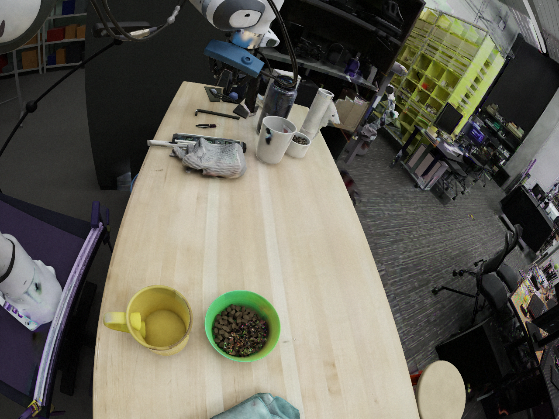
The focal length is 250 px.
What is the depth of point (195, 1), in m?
0.358
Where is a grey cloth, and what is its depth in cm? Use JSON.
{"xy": [218, 156], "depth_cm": 59.1}
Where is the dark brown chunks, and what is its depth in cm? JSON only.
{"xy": [237, 347], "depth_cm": 34.8}
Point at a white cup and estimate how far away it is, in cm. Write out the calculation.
Pixel: (271, 152)
Endpoints: (260, 160), (283, 117)
Size in pixels = √((283 − 260)² + (160 − 117)²) = 49 px
True size ≈ 14.3 cm
Depth = focal length × true size ÷ size in pixels = 250 × 14.3 ÷ 49 = 73.0 cm
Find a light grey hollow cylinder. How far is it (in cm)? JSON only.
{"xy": [322, 109], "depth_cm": 76.8}
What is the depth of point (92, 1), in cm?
14.1
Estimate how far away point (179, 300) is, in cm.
31.3
